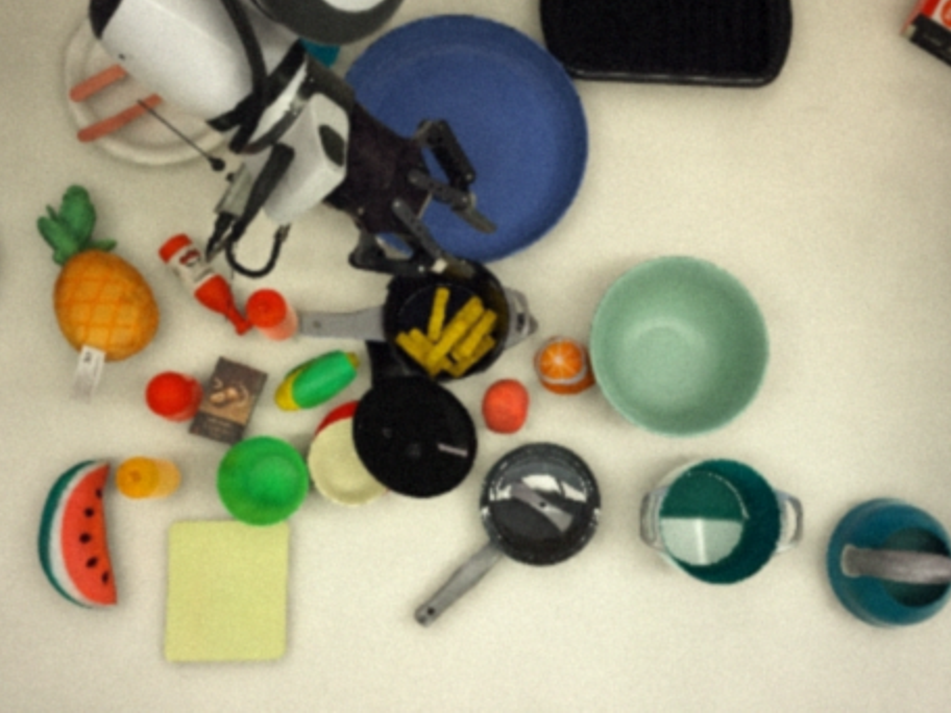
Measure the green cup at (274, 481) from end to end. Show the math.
True size: about 8.7 cm
Endpoints: (216, 481), (308, 481)
Apparent size = 308 - 216 = 92 px
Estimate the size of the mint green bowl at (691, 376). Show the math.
True size: about 16.6 cm
Endpoints: (678, 256), (678, 437)
Apparent size = 437 - 256 = 181 px
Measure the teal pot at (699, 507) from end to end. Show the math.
True size: about 12.0 cm
Endpoints: (660, 481), (771, 557)
Apparent size = sqrt((771 - 660)^2 + (557 - 481)^2) = 135 px
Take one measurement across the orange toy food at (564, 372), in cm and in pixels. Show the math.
True size: about 5.7 cm
Endpoints: (555, 335), (570, 393)
Apparent size = sqrt((570 - 555)^2 + (393 - 335)^2) = 60 px
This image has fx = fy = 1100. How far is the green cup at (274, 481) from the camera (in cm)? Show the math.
Depth = focal length * true size / apparent size = 1100 * 8.7 / 92 = 104.0 cm
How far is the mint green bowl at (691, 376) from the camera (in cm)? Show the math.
Depth = focal length * true size / apparent size = 1100 * 16.6 / 181 = 100.9 cm
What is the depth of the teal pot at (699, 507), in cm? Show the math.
Depth = focal length * true size / apparent size = 1100 * 12.0 / 135 = 97.8 cm
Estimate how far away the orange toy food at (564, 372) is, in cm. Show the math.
Depth = focal length * true size / apparent size = 1100 * 5.7 / 60 = 104.5 cm
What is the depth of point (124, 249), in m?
1.04
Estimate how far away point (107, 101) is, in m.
1.06
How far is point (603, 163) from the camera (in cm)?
110.7
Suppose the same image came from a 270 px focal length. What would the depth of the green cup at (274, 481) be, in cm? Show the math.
Depth = focal length * true size / apparent size = 270 * 8.7 / 92 = 25.5 cm
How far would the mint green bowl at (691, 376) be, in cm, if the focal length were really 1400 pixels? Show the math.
Depth = focal length * true size / apparent size = 1400 * 16.6 / 181 = 128.4 cm
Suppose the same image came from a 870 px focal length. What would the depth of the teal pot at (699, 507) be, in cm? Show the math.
Depth = focal length * true size / apparent size = 870 * 12.0 / 135 = 77.3 cm
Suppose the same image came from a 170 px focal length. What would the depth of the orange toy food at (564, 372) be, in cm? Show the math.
Depth = focal length * true size / apparent size = 170 * 5.7 / 60 = 16.1 cm
